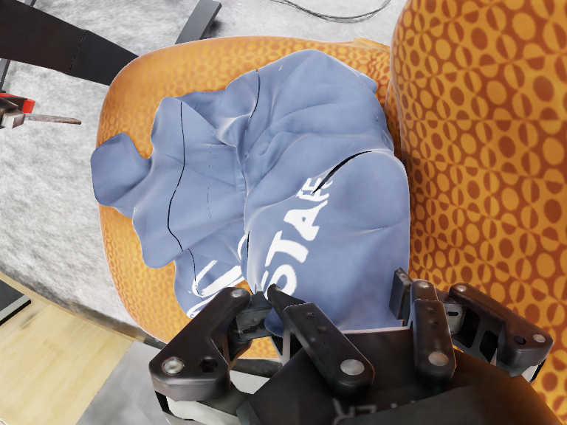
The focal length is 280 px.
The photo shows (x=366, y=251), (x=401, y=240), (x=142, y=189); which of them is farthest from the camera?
(x=142, y=189)

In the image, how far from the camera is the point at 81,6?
71.7cm

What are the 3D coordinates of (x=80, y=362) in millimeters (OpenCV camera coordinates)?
(-702, 521, 711)

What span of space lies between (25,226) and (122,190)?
1.121 metres

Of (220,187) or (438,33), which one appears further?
(220,187)

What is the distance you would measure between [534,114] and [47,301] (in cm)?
164.3

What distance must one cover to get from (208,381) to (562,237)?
16.4 centimetres

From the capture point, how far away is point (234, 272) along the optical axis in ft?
1.194

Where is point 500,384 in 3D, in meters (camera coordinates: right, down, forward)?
(0.038, 0.030, 0.033)

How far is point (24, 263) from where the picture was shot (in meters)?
0.980

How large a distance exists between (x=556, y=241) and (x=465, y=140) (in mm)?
83

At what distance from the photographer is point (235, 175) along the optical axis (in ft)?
0.844

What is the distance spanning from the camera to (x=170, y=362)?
6.8cm

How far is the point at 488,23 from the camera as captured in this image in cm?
9.2

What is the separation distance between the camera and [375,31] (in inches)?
29.59

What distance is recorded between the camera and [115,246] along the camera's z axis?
0.418 meters

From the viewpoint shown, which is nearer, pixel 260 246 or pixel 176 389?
pixel 176 389
